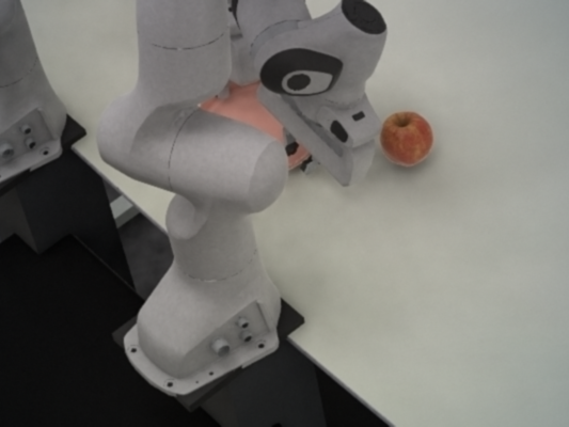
Question: Compute the norm of the vector from the surface at (20, 356) to the red apple at pixel (410, 129).
Answer: About 0.68 metres

Question: distance from camera to the red apple at pixel (410, 129)?
Answer: About 2.90 metres

Question: Am I right that the surface at (202, 304) is closer to the camera than the surface at (57, 283), or not? (yes/no)
Answer: Yes

Question: is the surface at (539, 103) nearer to camera compared to the surface at (201, 186)
(yes/no)
Answer: No

Question: Along the viewing direction, how far away is the surface at (543, 214)?
Answer: About 2.87 metres

